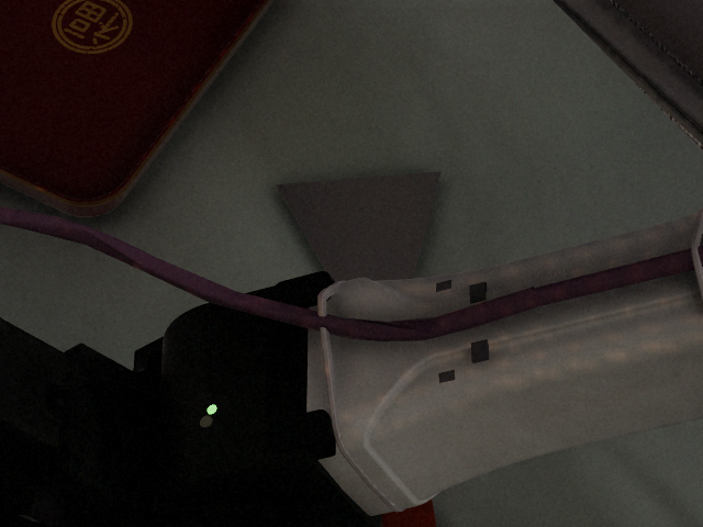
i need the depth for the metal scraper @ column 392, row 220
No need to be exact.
128 centimetres.
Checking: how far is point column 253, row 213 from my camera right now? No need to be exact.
129 centimetres.
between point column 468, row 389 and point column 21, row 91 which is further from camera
Point column 21, row 91.
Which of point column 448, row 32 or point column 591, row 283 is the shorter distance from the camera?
Point column 591, row 283.
